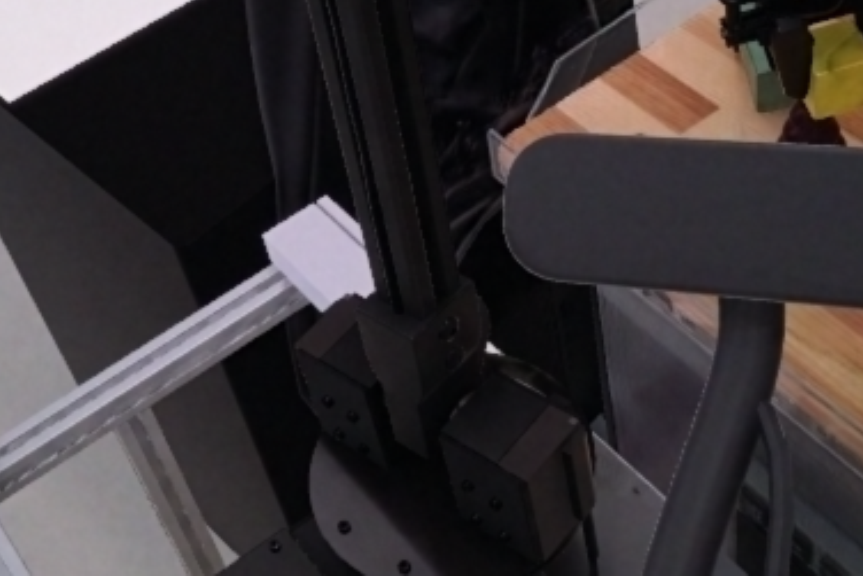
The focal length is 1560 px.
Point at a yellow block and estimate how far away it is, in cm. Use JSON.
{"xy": [836, 90], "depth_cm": 69.3}
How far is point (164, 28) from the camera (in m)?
1.046
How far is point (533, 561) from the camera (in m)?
0.521
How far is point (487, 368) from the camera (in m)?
0.584
